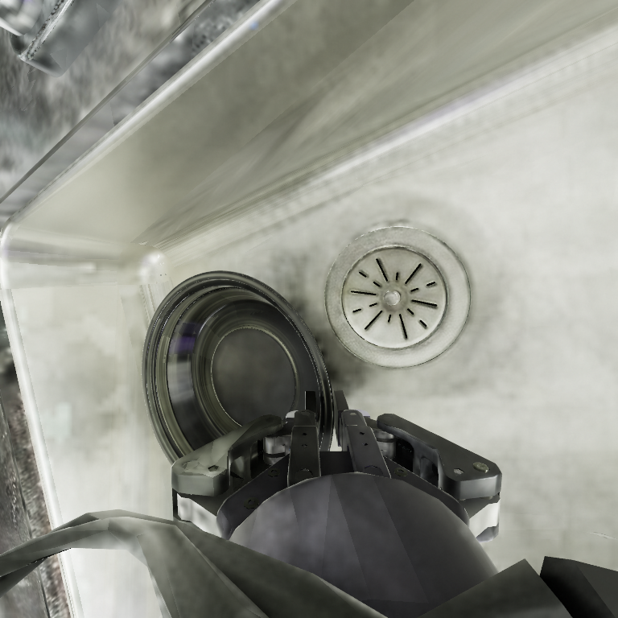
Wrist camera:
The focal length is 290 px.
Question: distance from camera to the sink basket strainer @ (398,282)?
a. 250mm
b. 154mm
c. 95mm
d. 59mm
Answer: a.

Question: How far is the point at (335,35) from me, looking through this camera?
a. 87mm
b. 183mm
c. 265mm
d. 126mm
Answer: d.

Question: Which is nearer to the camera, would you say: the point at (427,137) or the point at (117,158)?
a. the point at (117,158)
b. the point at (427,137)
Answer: a.

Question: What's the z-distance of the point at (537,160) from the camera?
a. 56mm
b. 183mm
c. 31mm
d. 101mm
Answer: b.

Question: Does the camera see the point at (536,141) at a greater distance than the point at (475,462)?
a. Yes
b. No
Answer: a.

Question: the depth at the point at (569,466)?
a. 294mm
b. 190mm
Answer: b.

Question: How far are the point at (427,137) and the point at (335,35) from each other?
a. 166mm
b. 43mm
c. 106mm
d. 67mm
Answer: c.

